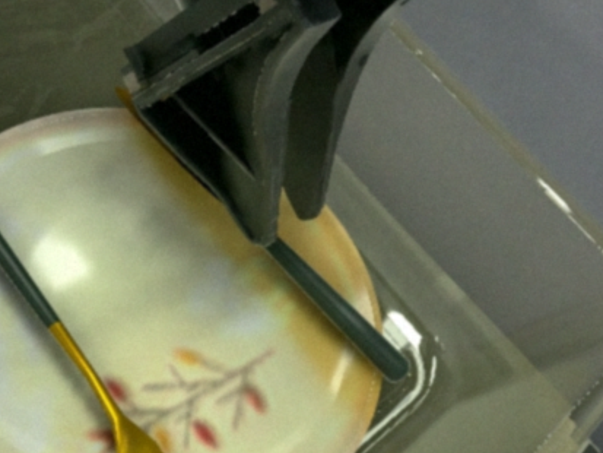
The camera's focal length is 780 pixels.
distance between the utensil located at <365, 332> and the spot at pixel <98, 288> - 11.8 centimetres
the utensil located at <365, 332> z-depth - 34.7 centimetres
distance camera to the spot at pixel <264, 252> - 37.6 centimetres
the spot at pixel <286, 76> distance from viewpoint - 27.5 centimetres
the spot at pixel <98, 288> distance to camera - 33.0 centimetres
the spot at pixel <354, 364> distance to camera - 35.2 centimetres
nearer item, the spot at pixel <276, 5> vs the spot at pixel <257, 326> - the spot at pixel <276, 5>
sensor-to-spot at pixel <16, 196> distance - 33.7 centimetres
